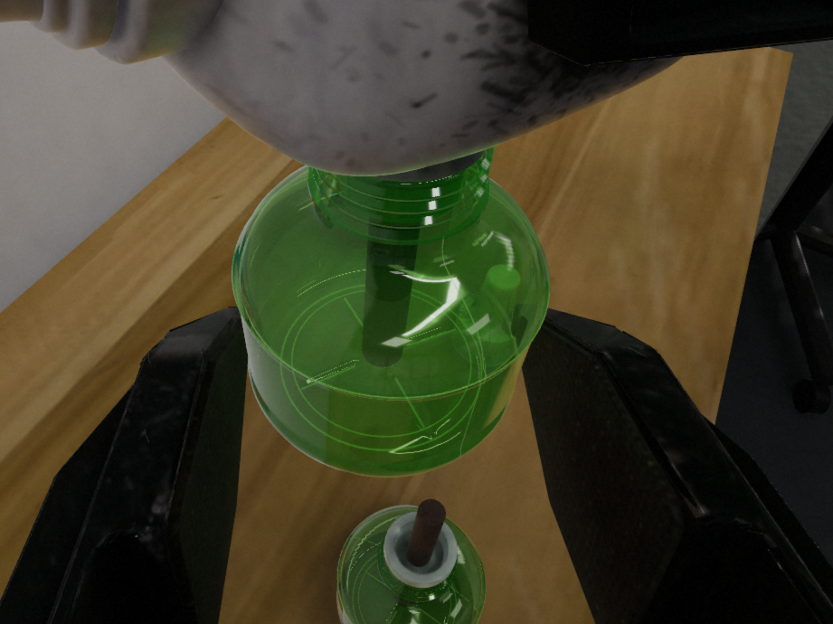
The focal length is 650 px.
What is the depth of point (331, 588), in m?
0.220
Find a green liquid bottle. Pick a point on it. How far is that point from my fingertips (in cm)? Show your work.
Where the fingertips would meet: pixel (382, 318), depth ~ 10.9 cm
Green liquid bottle: pixel (382, 286), depth ~ 7.8 cm
Forward = object depth - fingertip depth = 7.8 - 10.9 = -3.1 cm
Right of the fingertips ~ -0.1 cm
Down from the fingertips ~ -0.4 cm
Straight-line distance = sqrt(forward**2 + right**2 + down**2) = sqrt((-3.1)**2 + (-0.1)**2 + (-0.4)**2) = 3.1 cm
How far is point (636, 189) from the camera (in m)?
0.355
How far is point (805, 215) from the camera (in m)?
1.116
